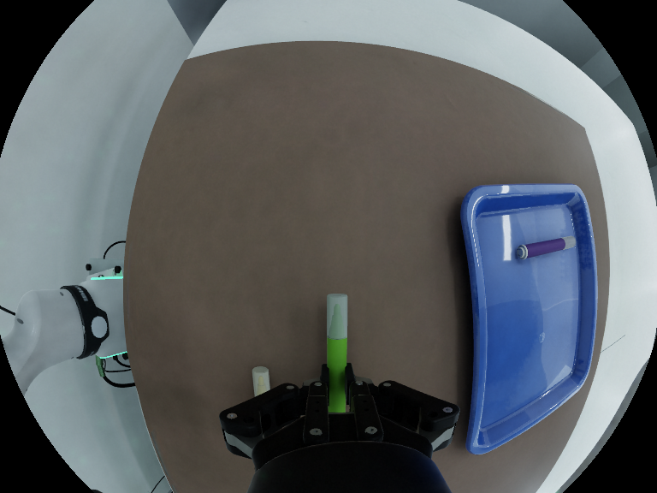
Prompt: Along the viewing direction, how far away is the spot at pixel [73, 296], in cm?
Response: 19.3 cm

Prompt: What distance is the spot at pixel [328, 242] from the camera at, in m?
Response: 0.216 m

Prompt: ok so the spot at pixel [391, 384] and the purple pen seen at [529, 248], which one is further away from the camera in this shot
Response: The purple pen seen at [529, 248]

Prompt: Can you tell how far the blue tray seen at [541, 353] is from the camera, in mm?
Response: 196 mm

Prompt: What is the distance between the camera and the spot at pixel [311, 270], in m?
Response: 0.214 m

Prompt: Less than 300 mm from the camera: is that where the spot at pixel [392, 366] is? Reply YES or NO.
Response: YES

